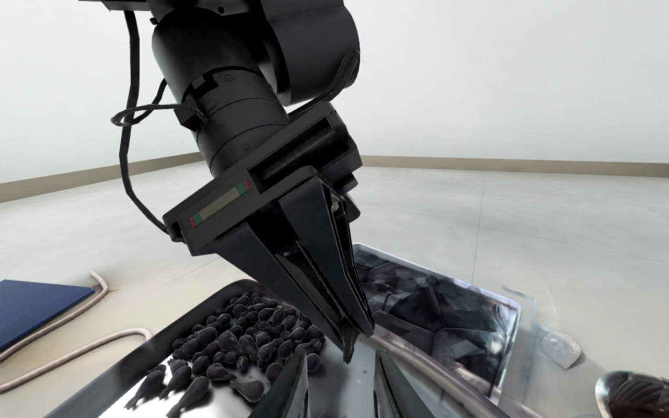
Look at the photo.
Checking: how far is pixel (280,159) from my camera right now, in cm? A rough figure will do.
11
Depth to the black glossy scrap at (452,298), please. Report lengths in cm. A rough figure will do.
42
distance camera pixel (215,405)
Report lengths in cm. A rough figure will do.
16
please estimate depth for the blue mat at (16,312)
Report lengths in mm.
442
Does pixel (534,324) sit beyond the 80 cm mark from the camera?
No
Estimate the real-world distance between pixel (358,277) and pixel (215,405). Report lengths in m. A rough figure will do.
0.15
